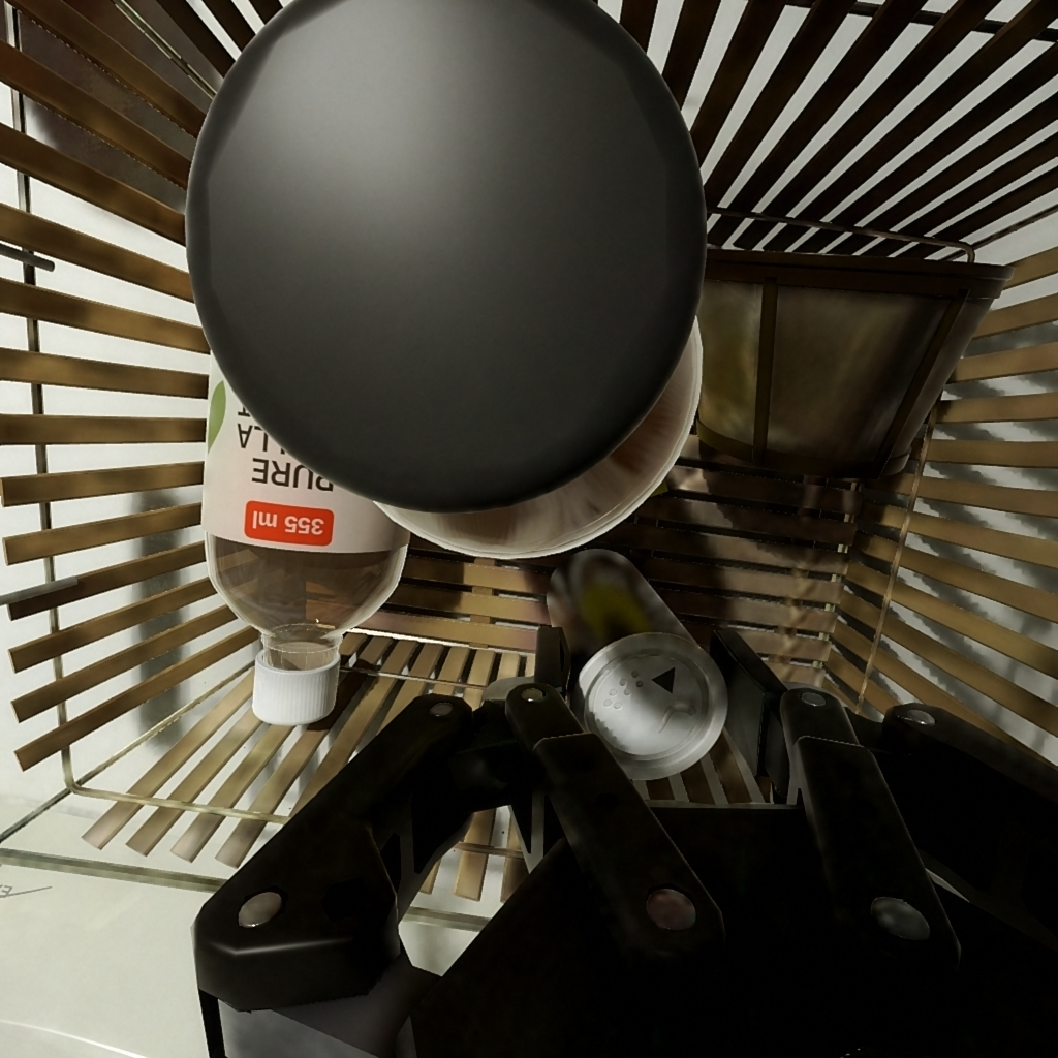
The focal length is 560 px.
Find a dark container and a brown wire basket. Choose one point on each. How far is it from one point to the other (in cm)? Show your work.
Dark container: at (844, 406), depth ≈ 14.5 cm
Brown wire basket: at (11, 228), depth ≈ 13.1 cm
Offset in the image plane ≈ 20.7 cm
Depth offset = 14.5 − 13.1 = 1.4 cm
Total distance = √(offset in the image plane² + depth offset²) = √(20.7² + 1.4²) = 20.7 cm
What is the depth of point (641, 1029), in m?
0.056
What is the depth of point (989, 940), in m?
0.067
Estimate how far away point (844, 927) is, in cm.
6.2
